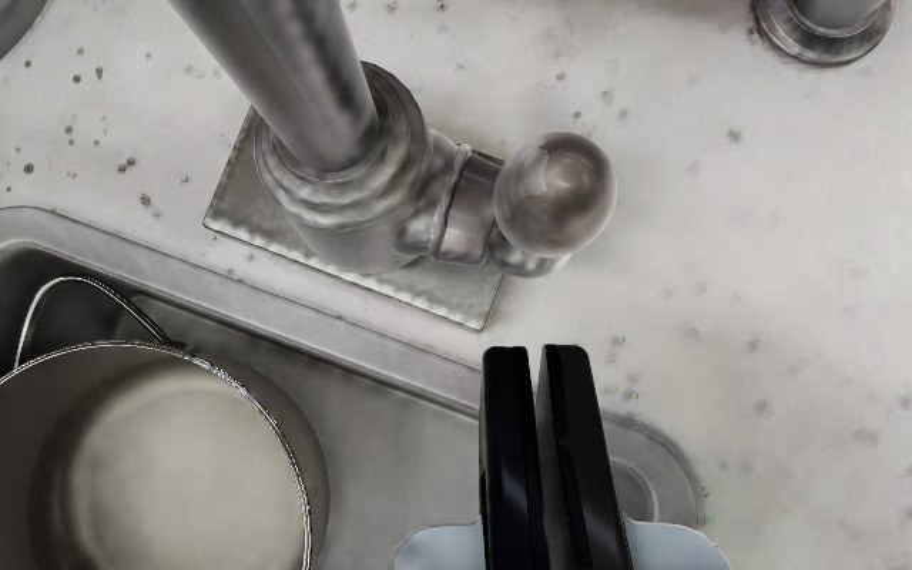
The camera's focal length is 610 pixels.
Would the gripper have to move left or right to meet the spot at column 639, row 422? right
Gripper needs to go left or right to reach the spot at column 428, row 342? left
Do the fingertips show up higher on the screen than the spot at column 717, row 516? yes
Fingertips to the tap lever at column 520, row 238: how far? 0.9 inches
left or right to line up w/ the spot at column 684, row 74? right
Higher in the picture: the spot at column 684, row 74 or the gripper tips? the spot at column 684, row 74
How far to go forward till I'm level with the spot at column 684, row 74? 5.2 inches
